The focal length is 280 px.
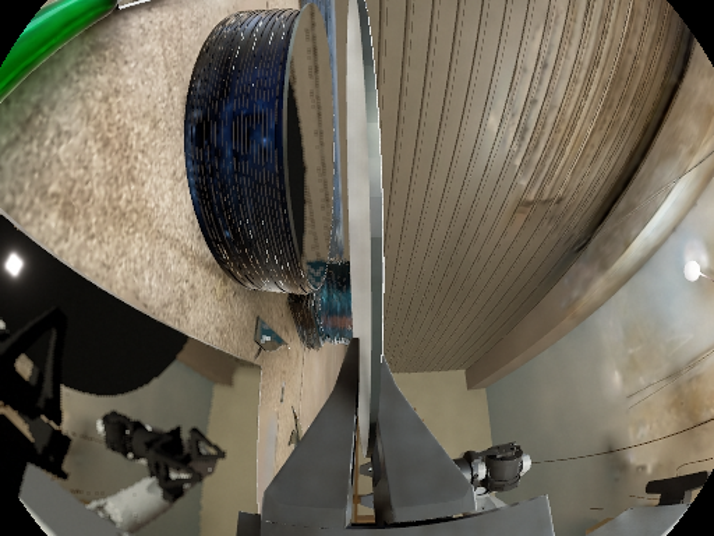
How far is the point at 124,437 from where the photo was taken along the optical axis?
0.267 ft

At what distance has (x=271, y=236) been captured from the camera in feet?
0.590

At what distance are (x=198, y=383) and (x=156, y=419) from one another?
0.050 meters

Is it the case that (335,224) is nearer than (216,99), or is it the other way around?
(216,99)

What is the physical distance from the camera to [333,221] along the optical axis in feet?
2.700

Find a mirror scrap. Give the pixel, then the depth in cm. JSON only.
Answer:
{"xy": [265, 332], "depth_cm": 30.9}

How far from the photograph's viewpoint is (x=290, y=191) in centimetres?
16.3

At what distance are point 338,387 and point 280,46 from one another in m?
0.191

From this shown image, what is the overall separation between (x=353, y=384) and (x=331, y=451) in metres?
0.028

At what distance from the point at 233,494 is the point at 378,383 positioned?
9.09 inches

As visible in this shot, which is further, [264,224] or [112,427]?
[264,224]

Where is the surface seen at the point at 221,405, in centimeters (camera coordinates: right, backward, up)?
(-10.6, -18.5, -10.7)

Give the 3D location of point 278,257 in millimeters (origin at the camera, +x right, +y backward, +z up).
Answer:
(-56, -194, 7)

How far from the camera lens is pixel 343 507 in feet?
0.150

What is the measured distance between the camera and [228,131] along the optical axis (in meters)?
0.142

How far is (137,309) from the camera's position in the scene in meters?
0.106

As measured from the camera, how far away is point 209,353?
0.178 metres

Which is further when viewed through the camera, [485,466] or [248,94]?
[485,466]
